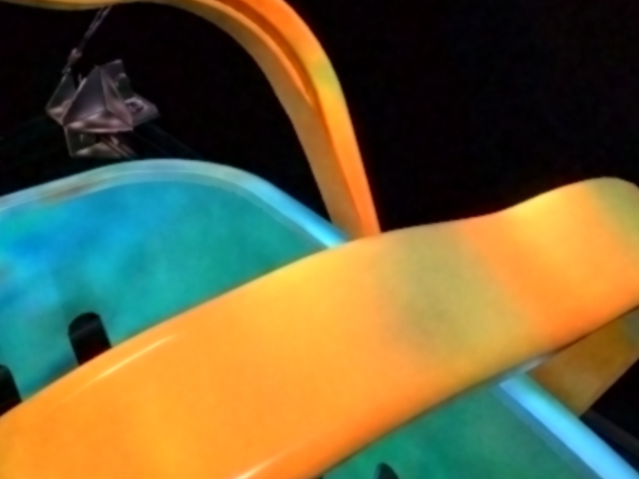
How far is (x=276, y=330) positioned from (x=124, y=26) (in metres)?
0.455

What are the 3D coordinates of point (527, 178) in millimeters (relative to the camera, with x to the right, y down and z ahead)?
(76, -22, 324)

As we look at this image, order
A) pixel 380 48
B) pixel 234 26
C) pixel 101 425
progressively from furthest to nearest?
1. pixel 380 48
2. pixel 234 26
3. pixel 101 425

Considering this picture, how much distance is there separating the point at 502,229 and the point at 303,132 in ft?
0.470

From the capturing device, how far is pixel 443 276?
10.0 cm

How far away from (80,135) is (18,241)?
272 millimetres

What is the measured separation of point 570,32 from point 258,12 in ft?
0.358

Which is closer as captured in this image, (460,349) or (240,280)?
(460,349)

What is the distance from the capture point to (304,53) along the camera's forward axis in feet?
0.774

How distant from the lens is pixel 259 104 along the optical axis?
0.440m

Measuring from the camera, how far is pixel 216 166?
286 millimetres

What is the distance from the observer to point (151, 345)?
3.36 inches

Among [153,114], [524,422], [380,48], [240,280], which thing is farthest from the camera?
[153,114]

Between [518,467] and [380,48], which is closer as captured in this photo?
[518,467]

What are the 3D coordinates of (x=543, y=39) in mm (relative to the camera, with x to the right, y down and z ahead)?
(74, -66, 292)

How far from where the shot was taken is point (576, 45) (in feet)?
0.927

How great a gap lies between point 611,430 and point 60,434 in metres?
0.294

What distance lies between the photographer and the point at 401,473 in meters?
0.249

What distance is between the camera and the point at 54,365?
299 mm

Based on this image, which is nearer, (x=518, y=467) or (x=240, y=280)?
(x=518, y=467)

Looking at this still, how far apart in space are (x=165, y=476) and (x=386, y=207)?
322mm

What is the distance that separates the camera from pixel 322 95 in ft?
0.787

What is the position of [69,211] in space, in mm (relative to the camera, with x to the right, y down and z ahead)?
(-76, -9, 282)
